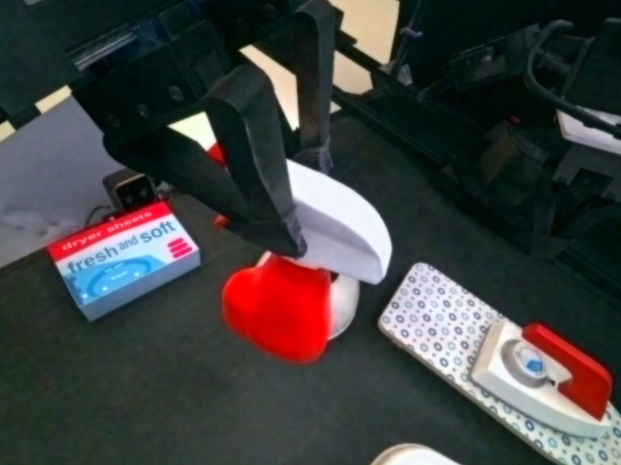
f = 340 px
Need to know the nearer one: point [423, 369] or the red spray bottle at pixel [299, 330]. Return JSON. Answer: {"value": "red spray bottle at pixel [299, 330]"}
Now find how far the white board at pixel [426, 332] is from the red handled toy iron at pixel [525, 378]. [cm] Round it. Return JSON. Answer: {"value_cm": 9}
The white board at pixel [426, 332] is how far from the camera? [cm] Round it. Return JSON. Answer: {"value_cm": 36}
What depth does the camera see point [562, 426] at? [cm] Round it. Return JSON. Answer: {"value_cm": 31}
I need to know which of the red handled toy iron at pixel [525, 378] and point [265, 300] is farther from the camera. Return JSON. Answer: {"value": "red handled toy iron at pixel [525, 378]"}
